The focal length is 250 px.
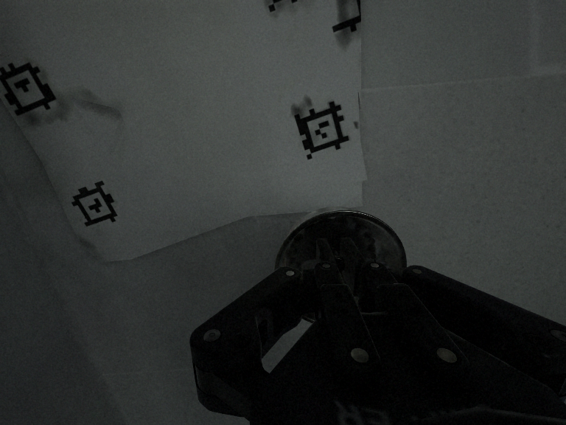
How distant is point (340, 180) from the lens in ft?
0.754

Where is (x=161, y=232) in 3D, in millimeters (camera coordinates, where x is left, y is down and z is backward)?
(121, 20, -247)

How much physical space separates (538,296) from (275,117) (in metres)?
0.338

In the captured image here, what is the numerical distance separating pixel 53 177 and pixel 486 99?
38.9cm

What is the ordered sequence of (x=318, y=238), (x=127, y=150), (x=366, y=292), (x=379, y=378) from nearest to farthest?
(x=379, y=378) → (x=366, y=292) → (x=318, y=238) → (x=127, y=150)

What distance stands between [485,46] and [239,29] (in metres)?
0.194

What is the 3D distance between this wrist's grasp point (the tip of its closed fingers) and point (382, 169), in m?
0.105

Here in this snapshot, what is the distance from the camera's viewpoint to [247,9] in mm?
189

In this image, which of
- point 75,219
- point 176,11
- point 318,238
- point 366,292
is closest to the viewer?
point 366,292

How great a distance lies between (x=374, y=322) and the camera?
0.298 feet

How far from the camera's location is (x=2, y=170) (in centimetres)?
23.0

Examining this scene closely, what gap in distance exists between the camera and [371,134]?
21.9 centimetres

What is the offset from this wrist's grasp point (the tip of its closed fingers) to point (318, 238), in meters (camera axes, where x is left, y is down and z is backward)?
(0.011, -0.009, 0.005)

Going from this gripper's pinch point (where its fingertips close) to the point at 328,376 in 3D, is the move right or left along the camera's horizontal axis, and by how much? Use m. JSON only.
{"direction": "left", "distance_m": 0.021}

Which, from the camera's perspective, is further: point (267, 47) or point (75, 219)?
point (75, 219)

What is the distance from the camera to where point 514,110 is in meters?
0.212

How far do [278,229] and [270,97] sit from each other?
120 millimetres

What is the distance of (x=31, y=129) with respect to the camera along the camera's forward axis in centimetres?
21.6

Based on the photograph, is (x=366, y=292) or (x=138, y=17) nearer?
(x=366, y=292)

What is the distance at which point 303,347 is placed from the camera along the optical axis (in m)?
0.080

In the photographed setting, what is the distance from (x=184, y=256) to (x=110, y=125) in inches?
5.36

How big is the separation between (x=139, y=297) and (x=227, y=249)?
0.117 m

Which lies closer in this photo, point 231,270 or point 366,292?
point 366,292

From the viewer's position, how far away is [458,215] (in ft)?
0.794

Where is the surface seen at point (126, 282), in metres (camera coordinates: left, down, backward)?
(0.169, 0.076, -0.268)

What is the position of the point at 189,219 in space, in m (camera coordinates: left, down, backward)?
(0.091, 0.007, -0.243)

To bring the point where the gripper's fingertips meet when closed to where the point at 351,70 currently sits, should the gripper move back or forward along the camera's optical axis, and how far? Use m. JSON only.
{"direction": "forward", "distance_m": 0.031}
